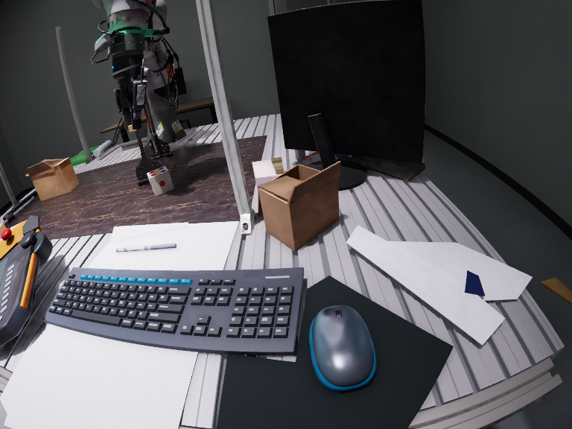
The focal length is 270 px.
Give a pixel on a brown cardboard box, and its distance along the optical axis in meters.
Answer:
(57,175), 0.811 meters

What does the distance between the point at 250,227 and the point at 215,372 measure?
26.5cm

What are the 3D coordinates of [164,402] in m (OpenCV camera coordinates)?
(-0.129, 0.199, 0.223)

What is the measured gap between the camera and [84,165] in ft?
3.909

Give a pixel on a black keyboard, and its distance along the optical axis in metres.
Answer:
[159, 310], 0.318 metres

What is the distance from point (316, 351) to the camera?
244mm

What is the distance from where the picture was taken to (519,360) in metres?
0.197

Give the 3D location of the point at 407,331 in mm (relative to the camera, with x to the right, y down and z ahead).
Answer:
(137, 131, 270)

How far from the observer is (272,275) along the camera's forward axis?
353 mm

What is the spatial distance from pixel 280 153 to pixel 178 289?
0.572 metres

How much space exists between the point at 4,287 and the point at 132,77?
489 mm

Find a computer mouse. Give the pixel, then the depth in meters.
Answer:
[339,369], 0.220 meters

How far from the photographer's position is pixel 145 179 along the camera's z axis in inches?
29.61

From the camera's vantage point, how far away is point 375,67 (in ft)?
1.545

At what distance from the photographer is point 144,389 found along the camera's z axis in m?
0.236

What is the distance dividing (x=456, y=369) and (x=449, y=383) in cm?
1.9

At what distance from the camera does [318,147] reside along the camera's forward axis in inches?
24.36

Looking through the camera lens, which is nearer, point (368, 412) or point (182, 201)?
point (368, 412)

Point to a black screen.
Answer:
(337, 85)

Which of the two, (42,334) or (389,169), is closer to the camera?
(42,334)
